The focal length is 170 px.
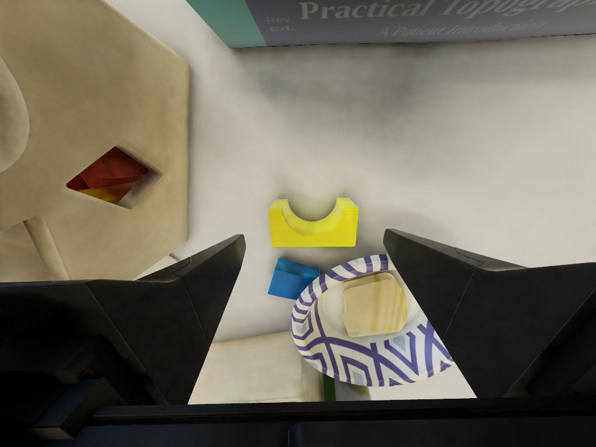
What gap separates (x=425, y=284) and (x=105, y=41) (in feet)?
0.551

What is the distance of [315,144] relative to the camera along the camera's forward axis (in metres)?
0.127

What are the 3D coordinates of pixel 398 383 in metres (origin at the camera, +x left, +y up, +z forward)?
(-0.096, -0.153, 0.165)

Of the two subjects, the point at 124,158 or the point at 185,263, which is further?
the point at 124,158

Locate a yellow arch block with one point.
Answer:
[285,230]

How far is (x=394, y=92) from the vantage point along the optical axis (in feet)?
0.368

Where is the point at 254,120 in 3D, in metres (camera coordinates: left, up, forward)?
(0.031, 0.074, 0.124)

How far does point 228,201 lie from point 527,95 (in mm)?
215

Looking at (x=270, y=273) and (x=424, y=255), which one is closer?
(x=424, y=255)

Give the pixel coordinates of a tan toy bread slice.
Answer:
(376, 292)

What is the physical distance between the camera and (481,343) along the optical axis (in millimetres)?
57

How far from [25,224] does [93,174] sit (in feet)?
0.135

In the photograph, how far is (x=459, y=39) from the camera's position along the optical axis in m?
0.098

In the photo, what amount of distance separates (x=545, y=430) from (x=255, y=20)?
14.9cm

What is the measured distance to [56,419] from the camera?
0.031 meters

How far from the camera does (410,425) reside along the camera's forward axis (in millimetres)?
24

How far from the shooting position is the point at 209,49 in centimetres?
11.1

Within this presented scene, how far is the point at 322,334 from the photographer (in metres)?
0.178

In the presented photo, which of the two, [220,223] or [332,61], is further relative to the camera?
[220,223]
